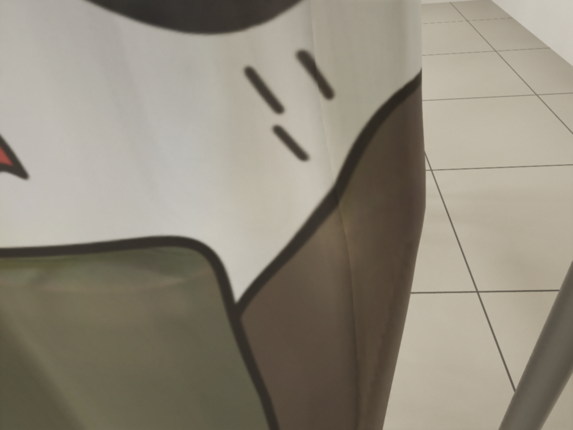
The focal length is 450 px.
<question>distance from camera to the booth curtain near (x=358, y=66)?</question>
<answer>256mm.</answer>
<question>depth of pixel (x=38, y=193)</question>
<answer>281mm.</answer>
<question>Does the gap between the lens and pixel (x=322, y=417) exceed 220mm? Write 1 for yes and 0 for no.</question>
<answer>1</answer>
